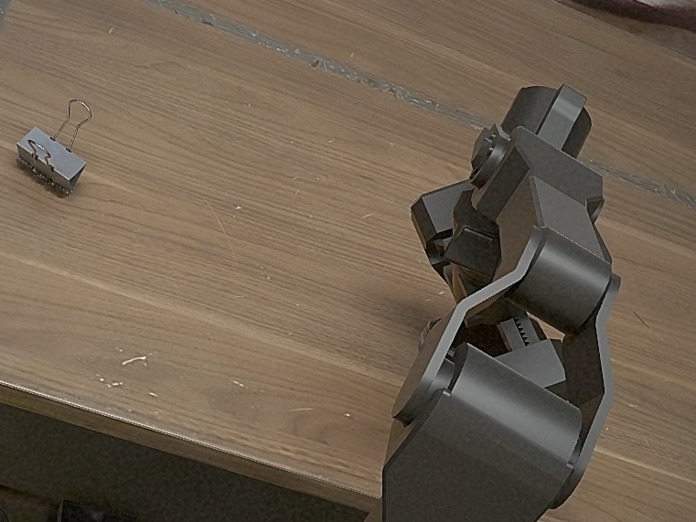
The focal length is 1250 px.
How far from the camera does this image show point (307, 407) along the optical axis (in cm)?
97.1

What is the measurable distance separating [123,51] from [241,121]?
124 millimetres

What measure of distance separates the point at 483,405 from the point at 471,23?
0.918m

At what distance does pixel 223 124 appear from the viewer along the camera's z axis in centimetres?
112.3

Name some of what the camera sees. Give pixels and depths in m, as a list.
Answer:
- binder clip (58,156): 0.977 m

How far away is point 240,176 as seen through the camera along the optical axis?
109.2 centimetres

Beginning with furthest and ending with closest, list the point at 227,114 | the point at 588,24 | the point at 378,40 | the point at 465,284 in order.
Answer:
1. the point at 588,24
2. the point at 378,40
3. the point at 227,114
4. the point at 465,284

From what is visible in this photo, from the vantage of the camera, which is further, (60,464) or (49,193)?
(60,464)

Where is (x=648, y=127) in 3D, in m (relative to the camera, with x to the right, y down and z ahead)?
(0.337, -0.149, 1.409)

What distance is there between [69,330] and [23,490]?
0.937 metres

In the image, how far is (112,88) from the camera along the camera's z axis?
1092 millimetres

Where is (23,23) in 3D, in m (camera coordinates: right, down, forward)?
(-0.286, -0.209, 1.094)

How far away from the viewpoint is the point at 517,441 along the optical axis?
53.1 centimetres

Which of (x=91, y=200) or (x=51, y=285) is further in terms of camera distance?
(x=91, y=200)

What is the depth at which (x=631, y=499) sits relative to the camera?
3.466 ft

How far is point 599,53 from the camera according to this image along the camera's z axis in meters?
1.459

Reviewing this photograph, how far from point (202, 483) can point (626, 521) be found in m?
0.990

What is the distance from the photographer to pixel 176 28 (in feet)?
3.855
